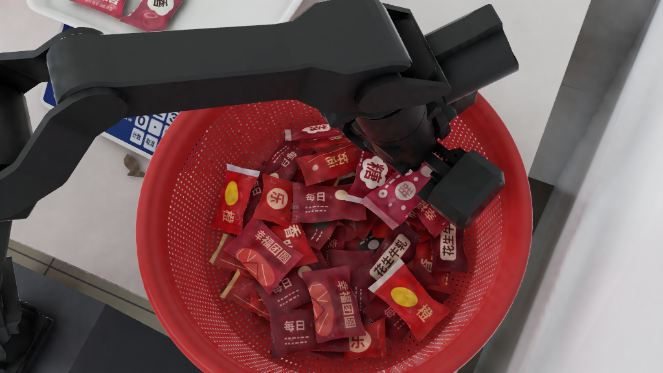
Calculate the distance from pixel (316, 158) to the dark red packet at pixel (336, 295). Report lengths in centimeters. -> 14.9 centimetres
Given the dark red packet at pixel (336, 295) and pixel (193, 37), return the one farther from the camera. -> The dark red packet at pixel (336, 295)
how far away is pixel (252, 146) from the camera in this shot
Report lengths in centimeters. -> 75.4 centimetres
